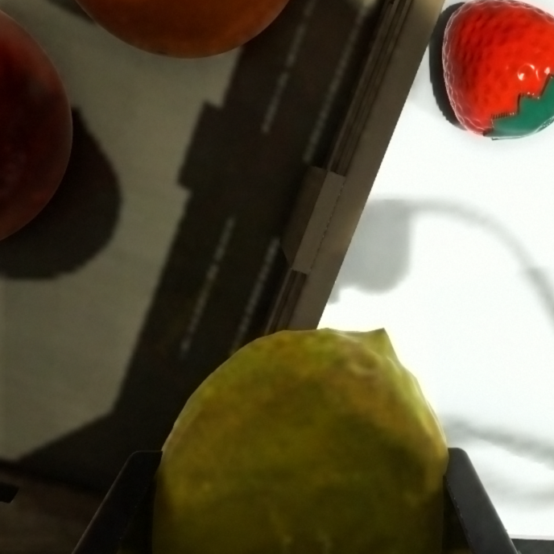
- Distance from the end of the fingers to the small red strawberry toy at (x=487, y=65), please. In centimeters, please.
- 13.6 cm.
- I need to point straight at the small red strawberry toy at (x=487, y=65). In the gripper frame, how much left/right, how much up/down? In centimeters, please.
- 5.8 cm to the right, then 9.1 cm up.
